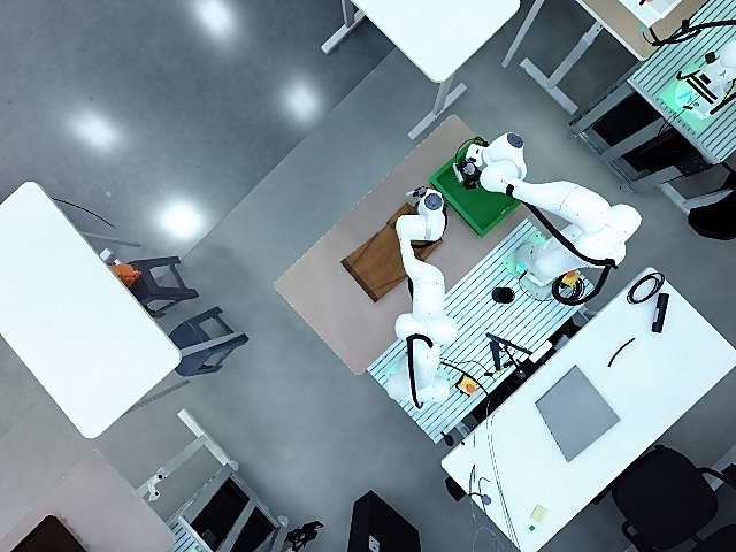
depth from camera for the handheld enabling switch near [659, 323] 6 ft.
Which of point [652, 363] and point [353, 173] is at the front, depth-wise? Point [652, 363].
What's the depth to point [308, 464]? 9 ft.
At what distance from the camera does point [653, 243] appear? 8 ft.
